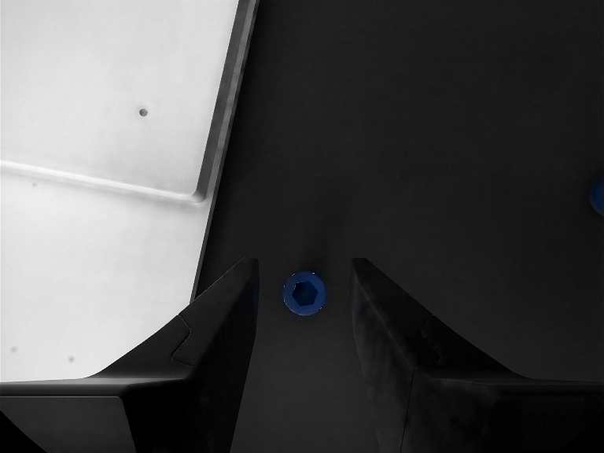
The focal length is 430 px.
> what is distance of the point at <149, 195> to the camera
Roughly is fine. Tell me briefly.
Looks like 15 centimetres.
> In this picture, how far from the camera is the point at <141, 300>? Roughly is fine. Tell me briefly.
Depth: 15 centimetres.
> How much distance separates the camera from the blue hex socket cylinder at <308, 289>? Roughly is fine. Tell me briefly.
About 13 centimetres from the camera.
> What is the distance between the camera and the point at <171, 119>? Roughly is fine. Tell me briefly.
Looks like 14 centimetres.
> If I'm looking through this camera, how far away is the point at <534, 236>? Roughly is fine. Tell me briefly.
16 centimetres, roughly.
